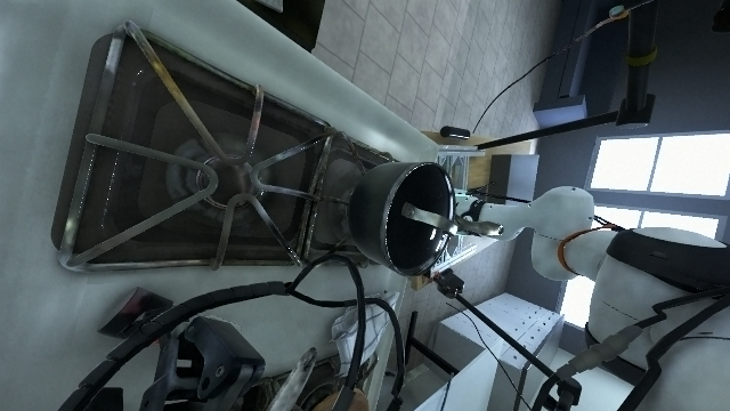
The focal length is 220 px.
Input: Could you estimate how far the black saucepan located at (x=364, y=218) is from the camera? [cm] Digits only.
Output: 28.3
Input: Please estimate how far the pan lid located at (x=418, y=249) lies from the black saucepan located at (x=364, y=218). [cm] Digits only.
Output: 8.7
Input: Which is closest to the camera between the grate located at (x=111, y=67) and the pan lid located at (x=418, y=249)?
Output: grate
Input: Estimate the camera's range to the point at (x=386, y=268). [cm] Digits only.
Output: 46.3
